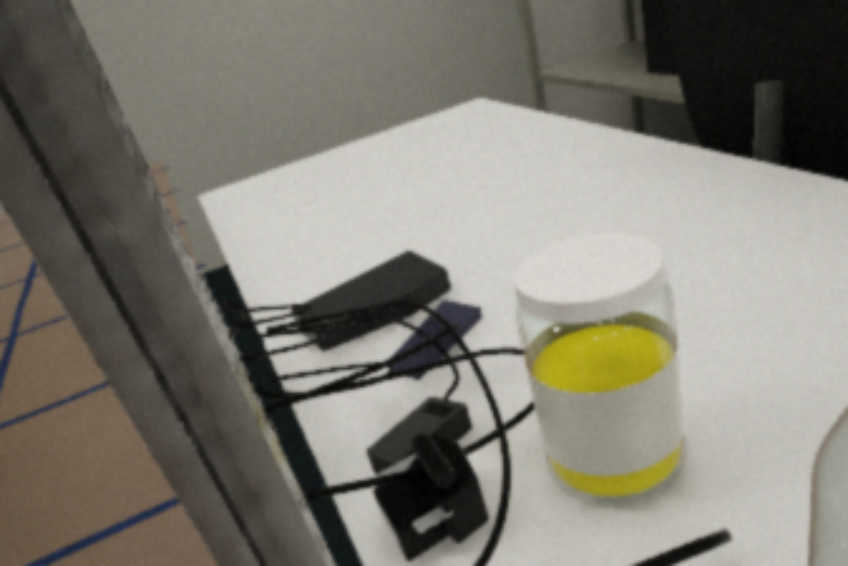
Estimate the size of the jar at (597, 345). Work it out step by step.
True size ≈ 19.0 cm
Opposite edges: (588, 234), (612, 505)
Size in pixels = sqrt((612 - 588)^2 + (505 - 234)^2) = 272 px
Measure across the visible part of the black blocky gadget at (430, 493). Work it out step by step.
True size ≈ 7.6 cm
Opposite edges: (382, 517), (475, 471)
Size in pixels = sqrt((475 - 382)^2 + (517 - 471)^2) = 104 px
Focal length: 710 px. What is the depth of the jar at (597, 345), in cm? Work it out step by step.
Distance = focal length * true size / size in pixels = 710 * 19.0 / 272 = 49.6 cm
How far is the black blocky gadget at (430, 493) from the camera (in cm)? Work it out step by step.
Distance = focal length * true size / size in pixels = 710 * 7.6 / 104 = 51.9 cm
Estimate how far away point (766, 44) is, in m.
0.968
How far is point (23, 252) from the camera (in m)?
1.176
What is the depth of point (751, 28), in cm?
97.6
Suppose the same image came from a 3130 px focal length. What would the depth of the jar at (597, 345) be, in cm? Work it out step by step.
Distance = focal length * true size / size in pixels = 3130 * 19.0 / 272 = 218.6 cm
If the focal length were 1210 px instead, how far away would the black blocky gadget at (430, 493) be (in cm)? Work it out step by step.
Distance = focal length * true size / size in pixels = 1210 * 7.6 / 104 = 88.4 cm
